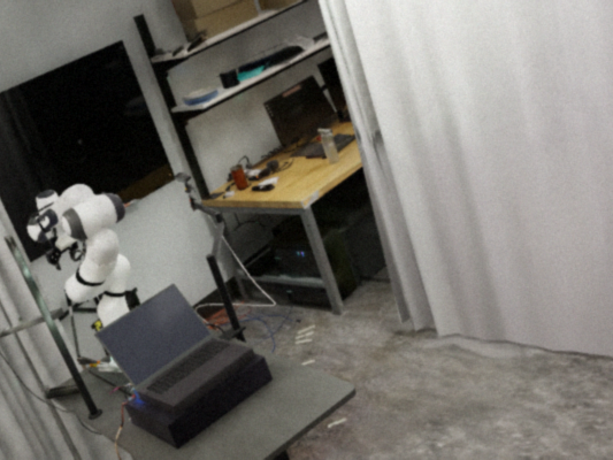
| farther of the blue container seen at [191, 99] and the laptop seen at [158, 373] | the blue container |
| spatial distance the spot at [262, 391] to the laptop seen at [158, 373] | 0.36m |
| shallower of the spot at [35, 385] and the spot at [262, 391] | the spot at [262, 391] |
